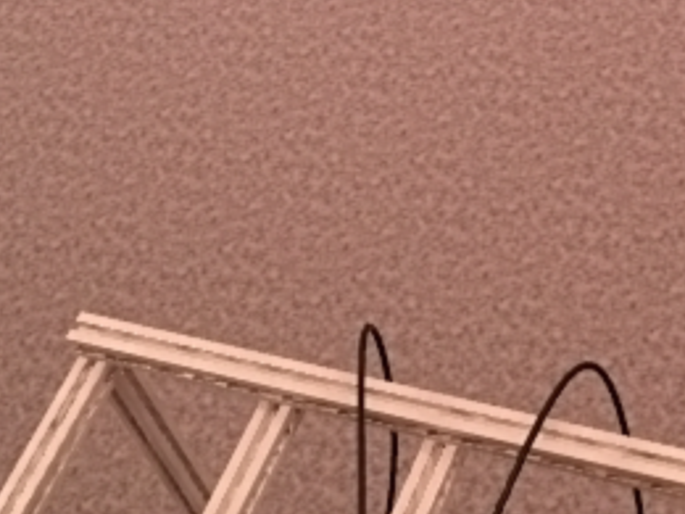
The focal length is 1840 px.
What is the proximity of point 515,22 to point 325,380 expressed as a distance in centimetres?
109.8

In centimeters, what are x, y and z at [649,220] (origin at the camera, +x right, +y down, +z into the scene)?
(31.3, -3.8, 186.1)

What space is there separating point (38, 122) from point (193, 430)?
0.50 m

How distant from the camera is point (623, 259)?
184.0cm

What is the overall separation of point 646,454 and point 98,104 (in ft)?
4.28

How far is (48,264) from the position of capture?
2.03 meters

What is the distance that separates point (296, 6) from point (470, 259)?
0.45m

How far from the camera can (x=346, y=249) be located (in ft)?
6.36

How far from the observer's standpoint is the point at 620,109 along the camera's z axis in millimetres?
1960

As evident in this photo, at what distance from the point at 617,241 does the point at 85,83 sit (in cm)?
69.2

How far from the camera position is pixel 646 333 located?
1779 mm

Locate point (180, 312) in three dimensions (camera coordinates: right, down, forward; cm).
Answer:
(-16.8, 5.8, 194.5)

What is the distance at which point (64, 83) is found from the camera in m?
2.20

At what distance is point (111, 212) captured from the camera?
2.05 meters

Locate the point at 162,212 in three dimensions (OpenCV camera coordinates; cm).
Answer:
(-19.5, -4.9, 203.6)

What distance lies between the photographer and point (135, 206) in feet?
6.73

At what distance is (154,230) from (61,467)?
3.080ft

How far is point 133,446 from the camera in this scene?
185.6 centimetres
